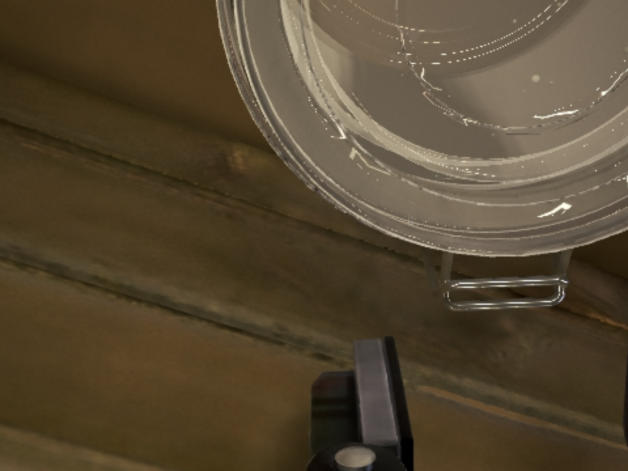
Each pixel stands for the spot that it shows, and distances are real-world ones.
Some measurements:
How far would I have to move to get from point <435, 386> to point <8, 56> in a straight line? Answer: Straight line: 14.1 cm.
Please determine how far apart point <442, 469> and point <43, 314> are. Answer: They're about 7.8 cm apart.
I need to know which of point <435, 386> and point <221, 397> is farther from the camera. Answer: Farther: point <435, 386>
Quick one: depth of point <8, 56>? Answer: That's 25.8 cm.
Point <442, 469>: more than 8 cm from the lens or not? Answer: Yes
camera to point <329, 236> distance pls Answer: It's 25.0 cm away.
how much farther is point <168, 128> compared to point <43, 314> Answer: 8.3 cm behind.
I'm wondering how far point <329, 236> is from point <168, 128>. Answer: roughly 5.2 cm
